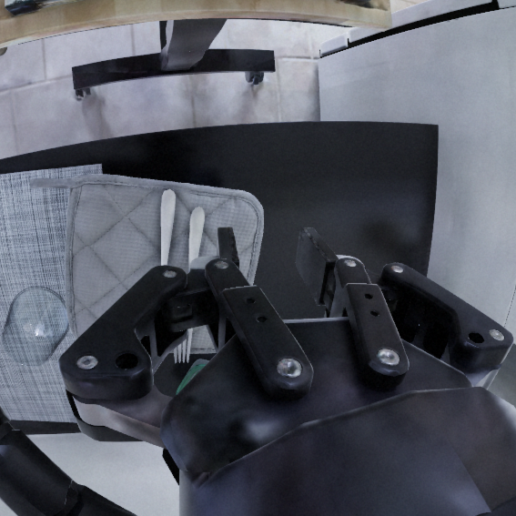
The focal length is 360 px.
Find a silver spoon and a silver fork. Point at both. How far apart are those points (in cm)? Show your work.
Silver spoon: at (166, 231), depth ≈ 35.2 cm
Silver fork: at (195, 215), depth ≈ 35.7 cm
Gap in the image plane ≈ 3.3 cm
Depth gap = 35.7 − 35.2 = 0.5 cm
Distance = √(gap in the image plane² + depth gap²) = √(3.3² + 0.5²) = 3.3 cm
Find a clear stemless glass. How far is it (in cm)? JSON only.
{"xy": [36, 315], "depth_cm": 39.7}
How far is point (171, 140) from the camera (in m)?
0.445
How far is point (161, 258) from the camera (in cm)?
35.8
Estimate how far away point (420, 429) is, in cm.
3.7
